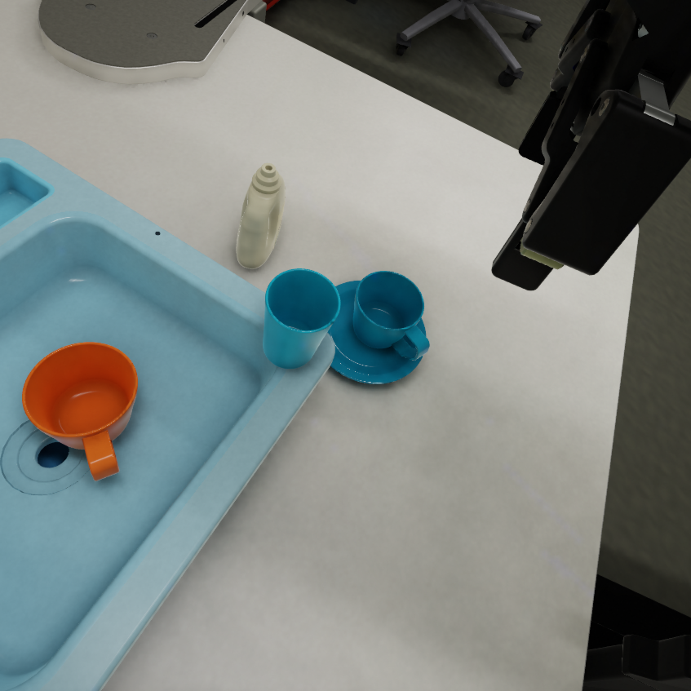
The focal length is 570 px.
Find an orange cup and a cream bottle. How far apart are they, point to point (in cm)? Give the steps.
Orange cup: pixel (95, 387), depth ≈ 35.0 cm
Cream bottle: pixel (269, 195), depth ≈ 43.7 cm
Gap in the image plane ≈ 15.7 cm
Depth gap = 43.7 − 35.0 = 8.7 cm
Distance = √(gap in the image plane² + depth gap²) = √(15.7² + 8.7²) = 17.9 cm
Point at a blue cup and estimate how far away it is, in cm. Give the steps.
Location: (395, 305)
Edge pixels: (391, 271), (391, 345)
Span in pixels = 345 − 271 = 74 px
Real span ≈ 6.0 cm
Distance = focal length × real span / span in pixels = 570 × 6.0 / 74 = 46.2 cm
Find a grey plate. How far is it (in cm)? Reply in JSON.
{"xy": [169, 15], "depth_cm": 61.2}
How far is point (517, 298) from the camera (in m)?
0.55
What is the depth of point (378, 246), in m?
0.54
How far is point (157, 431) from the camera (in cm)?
35.0
